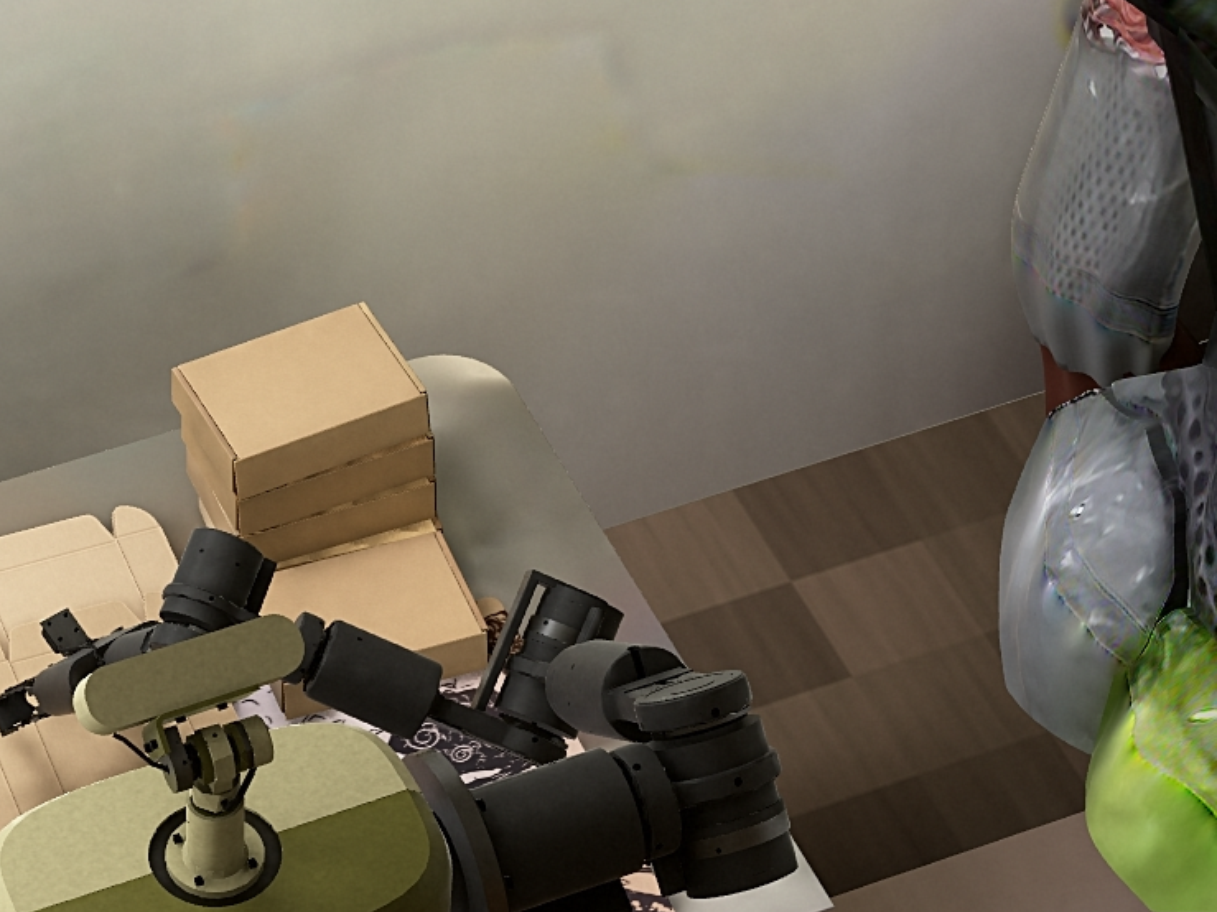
Give me a length estimate for the brown box at x=336, y=418. Answer in metres. about 0.19 m
